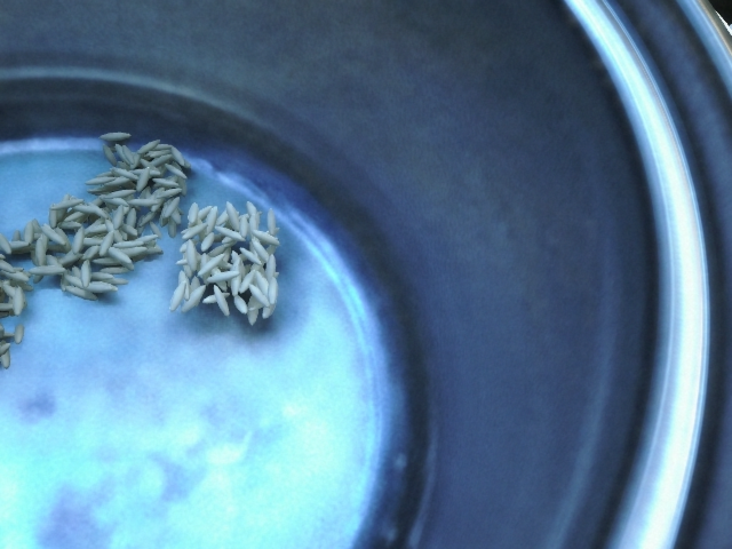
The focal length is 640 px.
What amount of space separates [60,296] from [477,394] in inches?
3.64

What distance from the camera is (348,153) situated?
0.152 metres

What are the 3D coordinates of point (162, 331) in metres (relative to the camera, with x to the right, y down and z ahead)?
(-0.044, 0.012, 0.141)

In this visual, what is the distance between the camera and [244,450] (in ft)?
0.426

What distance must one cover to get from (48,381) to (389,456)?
0.071 meters

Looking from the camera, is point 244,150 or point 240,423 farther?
point 244,150

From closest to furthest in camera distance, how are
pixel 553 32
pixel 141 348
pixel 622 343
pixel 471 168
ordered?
pixel 622 343
pixel 553 32
pixel 471 168
pixel 141 348

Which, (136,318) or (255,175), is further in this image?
(255,175)

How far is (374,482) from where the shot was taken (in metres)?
0.130

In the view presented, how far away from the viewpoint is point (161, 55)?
0.518 ft

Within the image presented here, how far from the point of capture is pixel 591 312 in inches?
2.88

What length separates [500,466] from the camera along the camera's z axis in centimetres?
8.8

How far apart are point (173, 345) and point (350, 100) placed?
66mm

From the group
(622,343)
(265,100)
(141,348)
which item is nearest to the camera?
(622,343)

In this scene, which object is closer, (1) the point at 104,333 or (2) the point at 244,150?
(1) the point at 104,333

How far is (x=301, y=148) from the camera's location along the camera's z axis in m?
0.163

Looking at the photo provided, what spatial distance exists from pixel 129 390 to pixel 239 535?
0.122ft

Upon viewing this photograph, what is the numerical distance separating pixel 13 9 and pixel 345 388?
11.3 centimetres

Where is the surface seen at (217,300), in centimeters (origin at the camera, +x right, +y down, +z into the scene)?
(-3.1, 0.5, 13.4)

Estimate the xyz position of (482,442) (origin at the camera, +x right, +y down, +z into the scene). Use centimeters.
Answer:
(1.8, 2.7, 10.2)

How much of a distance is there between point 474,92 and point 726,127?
0.167 ft

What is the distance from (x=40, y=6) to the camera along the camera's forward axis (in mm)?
146

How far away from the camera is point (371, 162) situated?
0.147m
